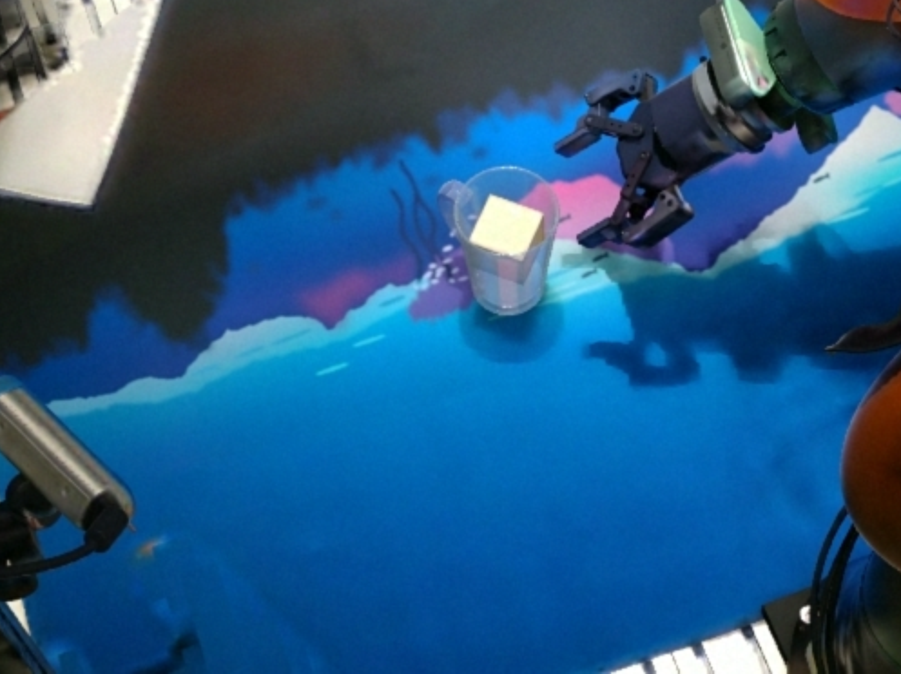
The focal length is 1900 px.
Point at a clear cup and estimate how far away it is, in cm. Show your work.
Pixel: (515, 285)
Endpoints: (464, 255), (558, 218)
Size in pixels = √((558 − 464)² + (255 − 218)²) = 101 px
Actual size ≈ 8.7 cm
Distance = focal length × actual size / size in pixels = 1900 × 8.7 / 101 = 163.7 cm
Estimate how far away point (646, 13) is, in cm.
189.4
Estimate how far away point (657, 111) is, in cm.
154.9
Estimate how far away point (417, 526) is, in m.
1.624
